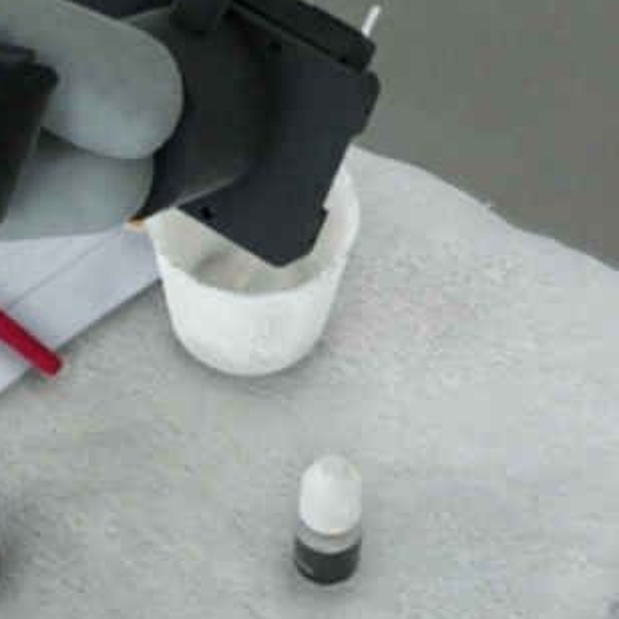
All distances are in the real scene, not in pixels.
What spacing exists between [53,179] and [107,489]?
19.4cm

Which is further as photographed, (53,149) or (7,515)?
(7,515)

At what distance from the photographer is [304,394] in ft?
4.002

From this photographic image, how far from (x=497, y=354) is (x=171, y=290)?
0.116 m

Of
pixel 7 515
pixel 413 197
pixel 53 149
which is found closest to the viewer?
pixel 53 149

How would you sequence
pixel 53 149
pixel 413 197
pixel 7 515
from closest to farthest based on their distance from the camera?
1. pixel 53 149
2. pixel 7 515
3. pixel 413 197

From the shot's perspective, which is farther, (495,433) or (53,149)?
(495,433)

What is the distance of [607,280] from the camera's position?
125.3cm

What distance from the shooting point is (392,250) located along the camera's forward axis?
1.255 m

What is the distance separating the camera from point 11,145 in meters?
0.998

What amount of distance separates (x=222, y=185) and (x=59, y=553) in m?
0.162

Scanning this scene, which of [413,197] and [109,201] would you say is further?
[413,197]

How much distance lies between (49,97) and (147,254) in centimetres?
24.4

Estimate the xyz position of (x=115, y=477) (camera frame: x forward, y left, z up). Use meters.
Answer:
(1.199, 0.064, -0.055)

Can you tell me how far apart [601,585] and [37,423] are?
193mm

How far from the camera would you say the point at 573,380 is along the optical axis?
1227 mm

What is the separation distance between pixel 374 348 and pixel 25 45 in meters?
0.267

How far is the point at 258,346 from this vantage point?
1201 millimetres

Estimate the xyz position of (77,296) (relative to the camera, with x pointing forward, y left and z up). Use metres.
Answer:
(1.234, 0.078, 0.004)

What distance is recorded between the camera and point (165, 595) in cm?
117.5

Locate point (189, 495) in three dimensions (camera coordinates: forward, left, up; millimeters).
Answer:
(1196, 39, -61)

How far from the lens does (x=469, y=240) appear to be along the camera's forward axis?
1262mm

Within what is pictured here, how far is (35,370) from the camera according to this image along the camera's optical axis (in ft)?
4.006
